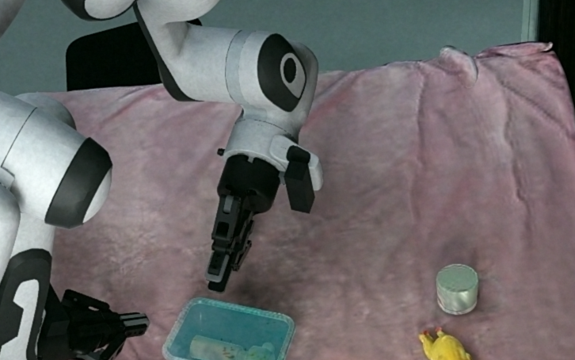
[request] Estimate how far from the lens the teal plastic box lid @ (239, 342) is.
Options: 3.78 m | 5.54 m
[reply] 3.78 m
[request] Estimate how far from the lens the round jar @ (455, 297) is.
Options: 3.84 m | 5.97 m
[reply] 3.84 m
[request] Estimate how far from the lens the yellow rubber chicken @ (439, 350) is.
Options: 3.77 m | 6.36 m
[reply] 3.77 m
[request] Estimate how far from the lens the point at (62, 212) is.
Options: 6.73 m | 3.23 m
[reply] 3.23 m
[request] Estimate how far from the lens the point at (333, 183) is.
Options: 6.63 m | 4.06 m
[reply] 4.06 m
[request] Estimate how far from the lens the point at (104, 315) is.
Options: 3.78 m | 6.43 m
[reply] 3.78 m
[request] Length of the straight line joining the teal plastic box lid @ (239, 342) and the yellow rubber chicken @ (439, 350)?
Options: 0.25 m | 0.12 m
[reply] 0.25 m
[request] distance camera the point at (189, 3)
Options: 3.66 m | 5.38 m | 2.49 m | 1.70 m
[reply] 3.66 m
